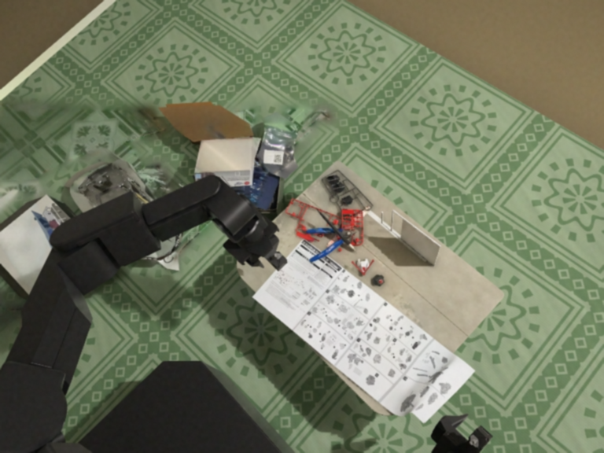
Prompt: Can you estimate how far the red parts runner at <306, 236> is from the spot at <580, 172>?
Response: 0.82 m

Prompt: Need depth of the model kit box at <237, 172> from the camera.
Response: 1.40 m

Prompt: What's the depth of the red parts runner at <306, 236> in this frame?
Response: 1.28 m

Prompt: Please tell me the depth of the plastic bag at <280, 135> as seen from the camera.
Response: 1.57 m

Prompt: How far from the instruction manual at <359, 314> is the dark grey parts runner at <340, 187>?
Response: 0.31 m

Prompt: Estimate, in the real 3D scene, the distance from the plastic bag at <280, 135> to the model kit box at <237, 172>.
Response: 0.24 m

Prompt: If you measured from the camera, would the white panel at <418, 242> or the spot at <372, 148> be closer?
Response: the white panel at <418, 242>

